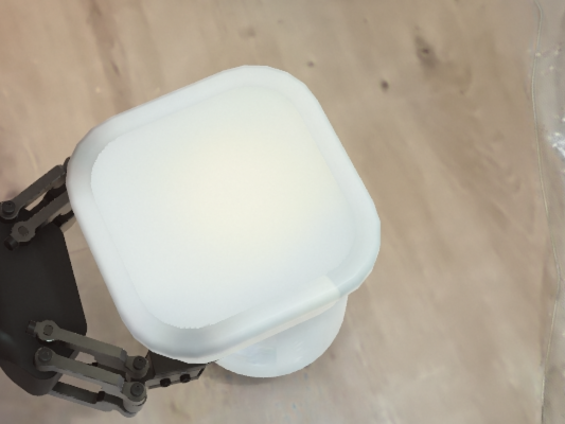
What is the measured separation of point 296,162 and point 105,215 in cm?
8.8

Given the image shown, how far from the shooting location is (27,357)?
0.630m

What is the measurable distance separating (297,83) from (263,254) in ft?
0.280

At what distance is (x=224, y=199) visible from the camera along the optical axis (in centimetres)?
60.4

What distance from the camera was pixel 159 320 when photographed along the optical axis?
58.1cm

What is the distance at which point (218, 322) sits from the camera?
1.905 ft

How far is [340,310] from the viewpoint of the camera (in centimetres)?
71.0

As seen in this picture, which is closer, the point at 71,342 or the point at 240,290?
the point at 240,290

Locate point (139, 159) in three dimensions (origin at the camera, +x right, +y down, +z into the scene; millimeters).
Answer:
(-64, -23, 612)

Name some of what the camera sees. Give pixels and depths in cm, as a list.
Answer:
- white plastic jar [205,189]: 60.6 cm

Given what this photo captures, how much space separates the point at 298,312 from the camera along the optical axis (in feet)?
1.912

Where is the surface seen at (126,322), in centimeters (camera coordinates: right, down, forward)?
(-6.6, 4.7, 58.1)

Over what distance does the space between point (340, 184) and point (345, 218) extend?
0.016 meters

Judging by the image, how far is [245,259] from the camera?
59.3 cm

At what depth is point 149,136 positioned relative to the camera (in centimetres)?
61.7

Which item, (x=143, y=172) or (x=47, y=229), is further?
(x=47, y=229)

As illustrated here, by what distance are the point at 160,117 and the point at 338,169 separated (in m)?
0.085
